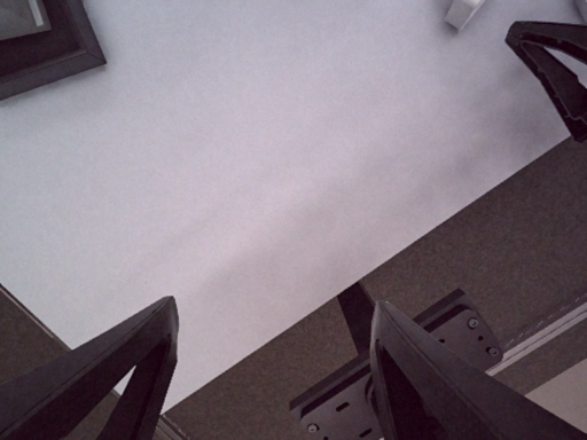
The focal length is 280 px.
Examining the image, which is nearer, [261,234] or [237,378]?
[261,234]

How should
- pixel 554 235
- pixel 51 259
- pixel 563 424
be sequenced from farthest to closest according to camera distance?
pixel 554 235
pixel 51 259
pixel 563 424

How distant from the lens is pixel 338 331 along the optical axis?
96.0 centimetres

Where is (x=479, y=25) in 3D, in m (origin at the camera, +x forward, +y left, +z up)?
(0.231, -0.153, 0.159)

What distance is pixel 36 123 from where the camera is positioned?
0.780 feet

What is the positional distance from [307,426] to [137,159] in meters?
0.299

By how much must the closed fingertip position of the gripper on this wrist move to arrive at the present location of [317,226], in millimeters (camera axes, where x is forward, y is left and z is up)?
(166, -29, 27)

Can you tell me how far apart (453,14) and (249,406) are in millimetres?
1185

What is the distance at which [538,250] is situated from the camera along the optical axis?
915 mm

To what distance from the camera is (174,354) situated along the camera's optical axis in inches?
3.61

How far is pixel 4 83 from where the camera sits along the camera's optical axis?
0.687ft

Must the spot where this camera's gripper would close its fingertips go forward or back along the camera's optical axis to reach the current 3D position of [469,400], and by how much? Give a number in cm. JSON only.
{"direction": "back", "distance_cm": 4.6}

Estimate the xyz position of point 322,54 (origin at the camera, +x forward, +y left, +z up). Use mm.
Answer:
(233, -24, 137)

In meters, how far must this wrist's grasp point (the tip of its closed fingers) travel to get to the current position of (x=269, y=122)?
0.188

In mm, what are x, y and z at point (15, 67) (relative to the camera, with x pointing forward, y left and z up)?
(224, 222, 122)

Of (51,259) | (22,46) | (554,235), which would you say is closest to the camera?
(22,46)

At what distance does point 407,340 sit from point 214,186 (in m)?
0.216

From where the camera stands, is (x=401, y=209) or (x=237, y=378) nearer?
(x=401, y=209)

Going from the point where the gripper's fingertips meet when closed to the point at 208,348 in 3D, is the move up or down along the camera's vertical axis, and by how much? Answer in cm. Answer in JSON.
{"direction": "down", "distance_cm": 9.8}

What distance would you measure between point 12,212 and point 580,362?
1580 millimetres

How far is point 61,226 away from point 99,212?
38 millimetres

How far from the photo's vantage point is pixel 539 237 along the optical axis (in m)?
0.906

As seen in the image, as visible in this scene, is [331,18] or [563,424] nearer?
[563,424]

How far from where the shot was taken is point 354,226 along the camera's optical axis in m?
0.263

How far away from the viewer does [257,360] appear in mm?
976

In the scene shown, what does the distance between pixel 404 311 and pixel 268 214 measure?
2.805ft

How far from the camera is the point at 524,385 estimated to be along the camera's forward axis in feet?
3.348
